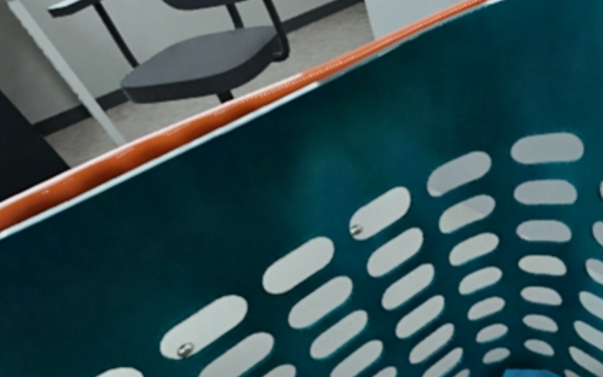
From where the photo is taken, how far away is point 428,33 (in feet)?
0.466

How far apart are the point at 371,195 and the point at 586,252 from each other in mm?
89

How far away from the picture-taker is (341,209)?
151 millimetres

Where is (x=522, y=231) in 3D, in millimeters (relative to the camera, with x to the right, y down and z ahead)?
(172, 30, 310)

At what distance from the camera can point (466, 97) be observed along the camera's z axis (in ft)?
0.490

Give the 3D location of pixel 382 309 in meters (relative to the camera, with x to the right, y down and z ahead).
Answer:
(0.033, 0.049, 0.171)

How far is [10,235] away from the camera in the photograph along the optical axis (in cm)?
12.0

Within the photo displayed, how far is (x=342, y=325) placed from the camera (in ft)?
1.018

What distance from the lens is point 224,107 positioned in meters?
0.141

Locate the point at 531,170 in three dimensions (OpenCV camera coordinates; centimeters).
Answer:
(8.7, -0.8, 15.3)

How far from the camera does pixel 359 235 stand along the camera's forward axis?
15.27 inches

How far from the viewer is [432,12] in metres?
0.296

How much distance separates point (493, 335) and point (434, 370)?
0.151 ft

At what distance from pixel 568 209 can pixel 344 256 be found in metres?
0.088

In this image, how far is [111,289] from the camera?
130mm
